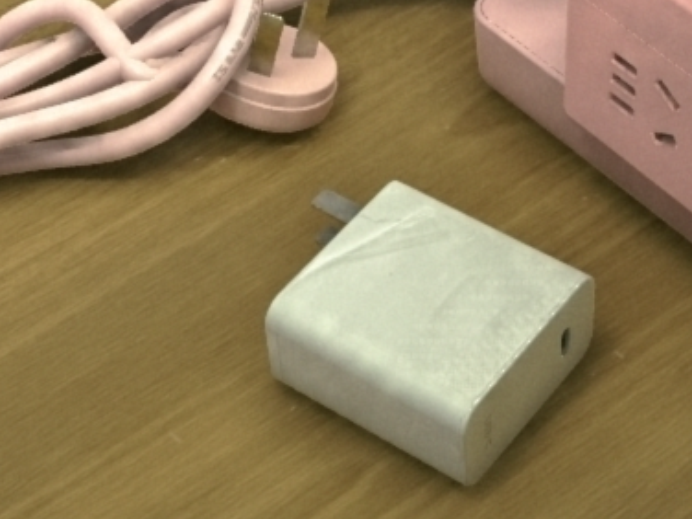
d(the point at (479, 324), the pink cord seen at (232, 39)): 11 centimeters
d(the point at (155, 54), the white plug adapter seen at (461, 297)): 11 centimeters
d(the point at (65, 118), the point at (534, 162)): 12 centimeters
